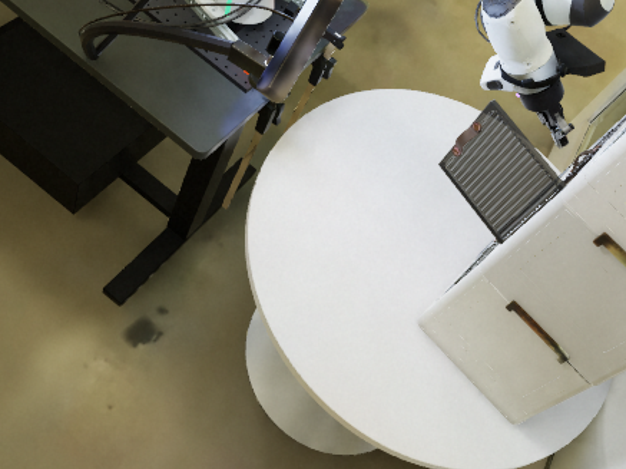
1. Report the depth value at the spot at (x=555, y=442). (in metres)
around 1.59 meters
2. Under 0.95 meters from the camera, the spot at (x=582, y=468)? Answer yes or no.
no
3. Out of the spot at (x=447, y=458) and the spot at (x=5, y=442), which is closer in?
the spot at (x=447, y=458)
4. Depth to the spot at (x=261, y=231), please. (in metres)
around 1.60 meters
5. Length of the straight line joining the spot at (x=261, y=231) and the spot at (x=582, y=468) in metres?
around 0.81 meters
